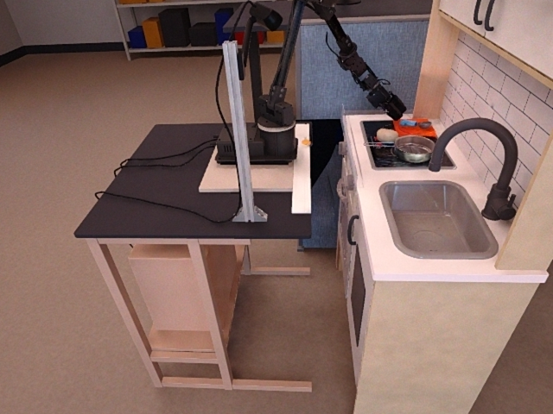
So how far away from us is the dark sink faucet at (505,213) in this picture?

approx. 67.7 centimetres

Which is the more distant of the silver metal pan at (407,149) and the toy oven door at (345,210)?

the toy oven door

The spot at (121,283) is how far from the camera?

approx. 89.0 centimetres

Which of the spot at (413,319) or the spot at (41,237) is the shorter distance from the camera?

the spot at (413,319)

How far is the toy oven door at (345,210) from the dark sink faucet at (505,213)?

approx. 51.8 centimetres

Between the spot at (531,360) and the spot at (66,252), which is at greater depth?

the spot at (66,252)

